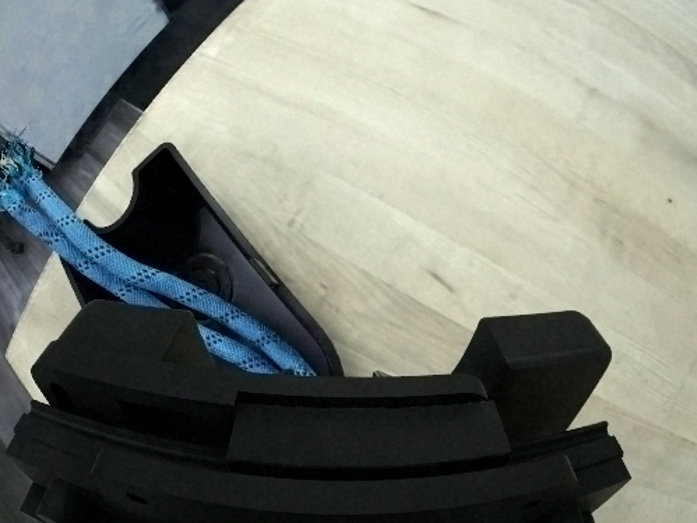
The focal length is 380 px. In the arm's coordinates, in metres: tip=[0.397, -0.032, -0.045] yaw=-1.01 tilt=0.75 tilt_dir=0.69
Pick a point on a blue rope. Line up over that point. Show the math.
Blue rope: pixel (213, 306)
Where the gripper would land: (334, 376)
Offset right in the picture ≈ -0.071 m
Offset up in the picture ≈ 0.030 m
Picture right, in the arm's axes = (cos(yaw), sin(yaw)) = (cos(-1.01), sin(-1.01)) = (0.532, -0.847)
Picture up, in the arm's axes = (-sin(yaw), cos(yaw)) = (0.847, 0.532)
Move = offset right × picture right + offset up × picture up = -0.071 × (0.532, -0.847) + 0.030 × (0.847, 0.532) = (-0.012, 0.076) m
Target = tip + move = (0.397, -0.032) + (-0.012, 0.076) = (0.385, 0.044) m
Distance to move = √((-0.012)² + 0.076²) = 0.077 m
Lined up already (within 0.02 m)? 0.077 ≥ 0.02, so no
